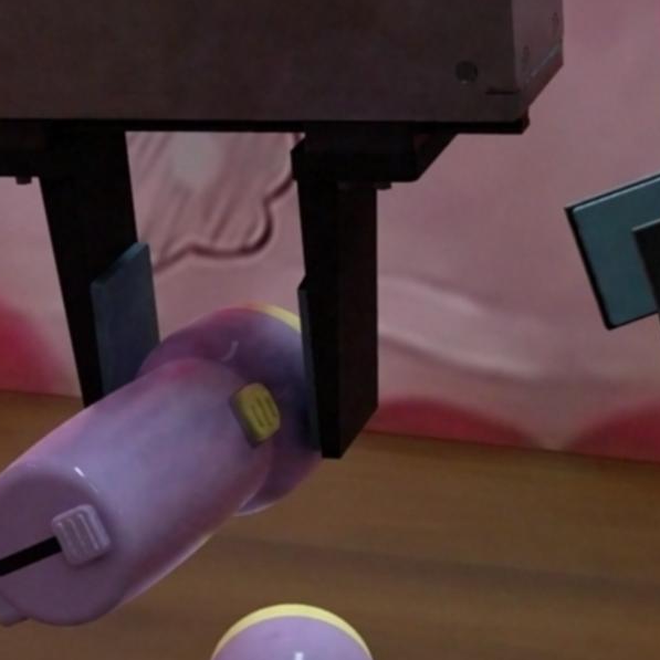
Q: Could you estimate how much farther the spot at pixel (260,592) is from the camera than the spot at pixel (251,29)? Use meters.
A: 0.271 m
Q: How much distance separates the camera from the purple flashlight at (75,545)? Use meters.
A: 0.482 m
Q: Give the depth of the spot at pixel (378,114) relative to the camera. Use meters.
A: 0.519 m
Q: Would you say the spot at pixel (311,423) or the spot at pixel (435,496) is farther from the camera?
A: the spot at pixel (435,496)
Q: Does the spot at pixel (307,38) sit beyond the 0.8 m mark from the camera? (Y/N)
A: N
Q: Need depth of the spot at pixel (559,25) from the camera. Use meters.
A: 0.542 m
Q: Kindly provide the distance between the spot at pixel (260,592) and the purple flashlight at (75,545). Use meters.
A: 0.313 m
